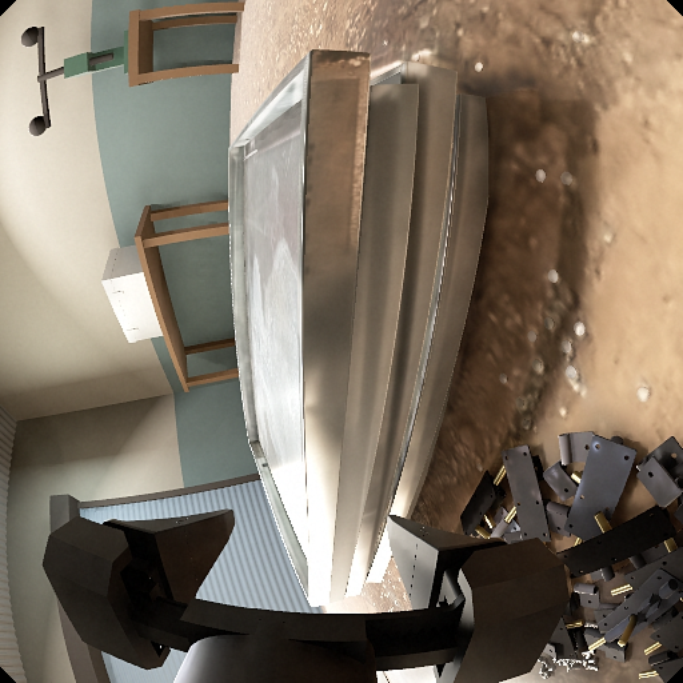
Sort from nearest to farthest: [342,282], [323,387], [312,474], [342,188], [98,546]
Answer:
[98,546] < [342,188] < [342,282] < [323,387] < [312,474]

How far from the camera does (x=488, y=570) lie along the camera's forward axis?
0.245ft

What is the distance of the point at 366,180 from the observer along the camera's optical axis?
0.494ft

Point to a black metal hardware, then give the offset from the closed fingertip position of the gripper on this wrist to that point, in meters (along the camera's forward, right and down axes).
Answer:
[644,532], offset (-0.065, 0.178, 0.002)

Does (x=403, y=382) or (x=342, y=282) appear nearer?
(x=342, y=282)

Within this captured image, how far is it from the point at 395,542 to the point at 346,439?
9.8 centimetres

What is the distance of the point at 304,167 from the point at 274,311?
232 millimetres

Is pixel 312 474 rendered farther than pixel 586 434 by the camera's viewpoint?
Yes

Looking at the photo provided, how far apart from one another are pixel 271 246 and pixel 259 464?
19.39 inches

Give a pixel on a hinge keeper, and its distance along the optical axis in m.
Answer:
(667, 488), 0.084 m

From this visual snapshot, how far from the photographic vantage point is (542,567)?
0.069m

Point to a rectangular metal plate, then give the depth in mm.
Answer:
(534,512), 177 mm

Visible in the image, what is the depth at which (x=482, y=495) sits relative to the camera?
0.234 meters

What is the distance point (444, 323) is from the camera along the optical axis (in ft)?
0.781

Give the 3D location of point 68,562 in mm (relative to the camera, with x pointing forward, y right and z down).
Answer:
(63, -92, 75)

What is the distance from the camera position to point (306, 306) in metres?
0.161

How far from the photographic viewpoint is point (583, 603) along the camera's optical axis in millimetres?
134

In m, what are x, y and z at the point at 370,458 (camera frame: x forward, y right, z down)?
(0.243, 0.023, 0.092)

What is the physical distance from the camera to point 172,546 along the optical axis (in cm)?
9.9

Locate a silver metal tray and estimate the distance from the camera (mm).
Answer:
(292, 130), 219 mm

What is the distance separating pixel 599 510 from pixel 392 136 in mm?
236
